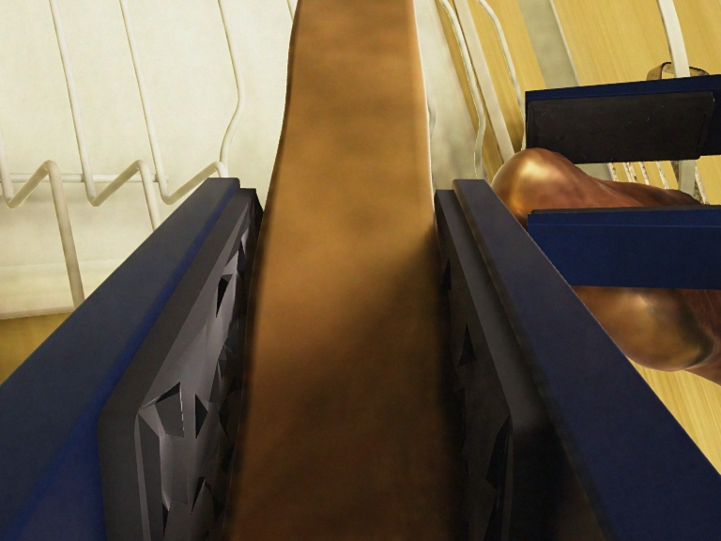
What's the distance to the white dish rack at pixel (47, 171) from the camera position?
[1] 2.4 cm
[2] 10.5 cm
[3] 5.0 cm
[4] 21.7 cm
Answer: [4]
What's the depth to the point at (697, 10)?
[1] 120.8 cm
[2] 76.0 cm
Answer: [2]
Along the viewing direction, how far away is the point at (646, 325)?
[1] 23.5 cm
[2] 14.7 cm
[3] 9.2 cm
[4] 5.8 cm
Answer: [1]
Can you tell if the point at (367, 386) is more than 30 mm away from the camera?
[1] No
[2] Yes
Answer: [2]
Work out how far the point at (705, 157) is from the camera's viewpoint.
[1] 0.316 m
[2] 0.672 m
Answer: [2]
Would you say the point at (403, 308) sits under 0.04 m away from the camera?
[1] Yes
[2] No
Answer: [2]
